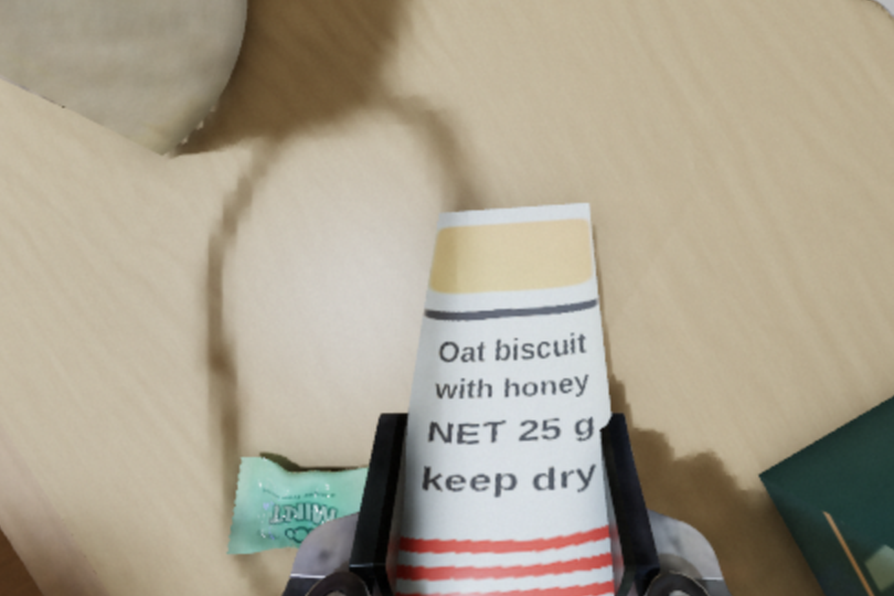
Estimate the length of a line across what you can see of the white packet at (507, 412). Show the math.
True size ≈ 4.9 cm
Edges: (408, 417), (610, 407)
Size in the image = √((610 − 408)² + (417 − 407)²) = 202 px
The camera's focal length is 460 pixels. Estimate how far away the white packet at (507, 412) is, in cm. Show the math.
Depth = focal length × true size / size in the image = 460 × 4.9 / 202 = 11.2 cm
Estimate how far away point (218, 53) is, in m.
0.166
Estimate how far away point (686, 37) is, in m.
0.179
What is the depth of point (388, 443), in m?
0.106
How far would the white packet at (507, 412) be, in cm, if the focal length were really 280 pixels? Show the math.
Depth = focal length × true size / size in the image = 280 × 4.9 / 202 = 6.8 cm
